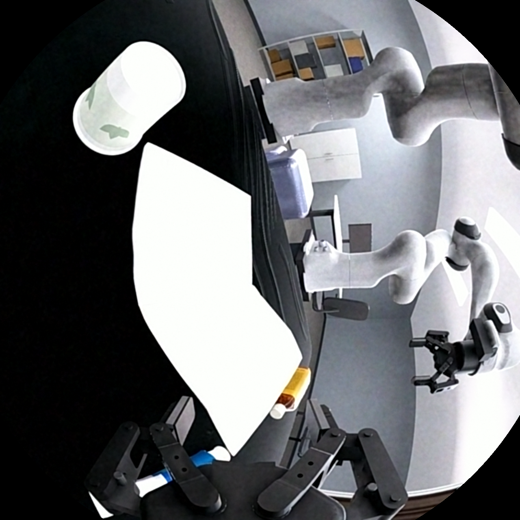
How far ahead, along the approach direction, is the white folded sheet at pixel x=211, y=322 from the gripper fingers? In cm, please. Number only.
6.9

Is the pointing axis of your fingers within 2.9 cm of the white folded sheet? (Y/N)
N

Suppose you drive the end effector forward by 2 cm. Would you still come up short of the spot at pixel x=267, y=402? (Y/N)
Y

For the spot at pixel x=151, y=335, what's the left/right correction for the gripper? In cm, please.
left by 9.1

In the image from the wrist camera, what shift lines the gripper up on the spot at pixel x=202, y=262? In cm, please.
left by 5.6; up by 11.3

How far should you strafe to line up with the spot at pixel x=267, y=402? In cm, please.
right by 1.6

